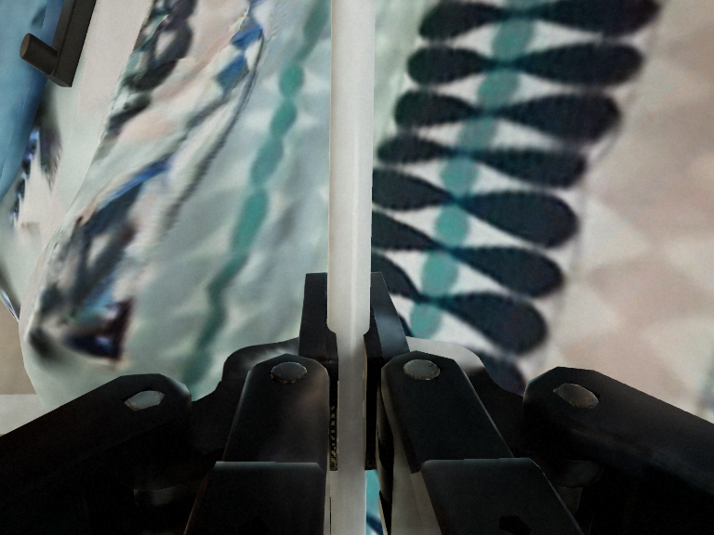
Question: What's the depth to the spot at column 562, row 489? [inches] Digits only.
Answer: 2.9

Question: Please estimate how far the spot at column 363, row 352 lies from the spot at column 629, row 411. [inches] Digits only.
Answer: 1.5

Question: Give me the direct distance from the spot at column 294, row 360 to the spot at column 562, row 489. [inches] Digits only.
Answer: 1.5

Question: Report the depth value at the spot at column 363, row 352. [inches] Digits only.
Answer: 3.6

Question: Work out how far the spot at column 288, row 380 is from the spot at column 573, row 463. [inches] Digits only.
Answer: 1.4

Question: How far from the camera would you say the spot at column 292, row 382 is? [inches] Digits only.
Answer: 2.9

